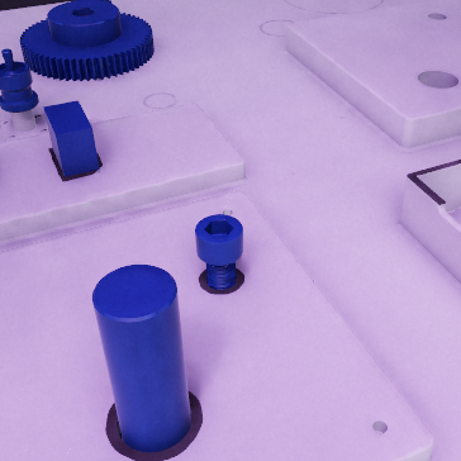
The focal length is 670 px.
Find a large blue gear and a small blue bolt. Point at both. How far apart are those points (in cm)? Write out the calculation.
Large blue gear: pixel (76, 46), depth ~ 30.9 cm
Small blue bolt: pixel (223, 229), depth ~ 18.3 cm
Difference across the image ~ 11.7 cm
Depth difference = 30.9 - 18.3 = 12.6 cm
Straight-line distance = sqrt(difference across the image**2 + depth difference**2) = sqrt(11.7**2 + 12.6**2) = 17.2 cm
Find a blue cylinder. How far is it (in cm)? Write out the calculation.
Position in the image: (157, 391)
Edges: (106, 362), (183, 354)
Span in pixels = sqrt((183 - 106)**2 + (362 - 354)**2) = 77 px
True span ~ 1.5 cm
Distance from the camera = focal length * true span / span in pixels = 670 * 1.5 / 77 = 13.1 cm
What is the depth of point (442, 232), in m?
0.20
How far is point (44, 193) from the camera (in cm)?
22.2
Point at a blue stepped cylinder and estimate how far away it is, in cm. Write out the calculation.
Position in the image: (18, 91)
Edges: (6, 49), (21, 111)
Span in pixels = sqrt((21 - 6)**2 + (111 - 49)**2) = 64 px
True span ~ 2.3 cm
Distance from the camera = focal length * true span / span in pixels = 670 * 2.3 / 64 = 24.1 cm
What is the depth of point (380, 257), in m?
0.21
